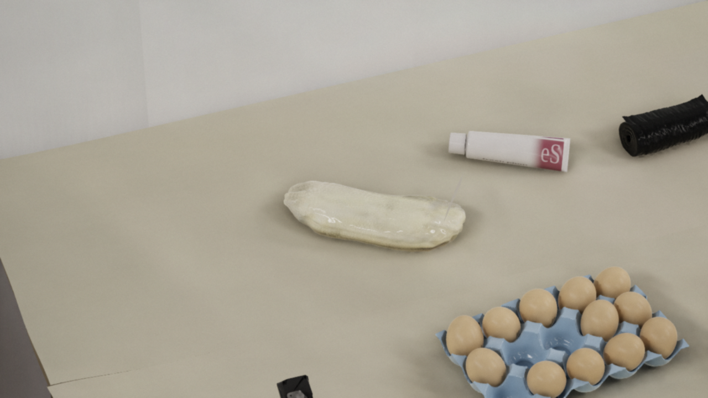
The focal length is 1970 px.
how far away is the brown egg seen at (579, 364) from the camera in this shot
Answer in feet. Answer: 6.8 feet
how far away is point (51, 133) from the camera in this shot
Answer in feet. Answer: 7.9 feet
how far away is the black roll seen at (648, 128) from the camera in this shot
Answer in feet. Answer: 7.9 feet
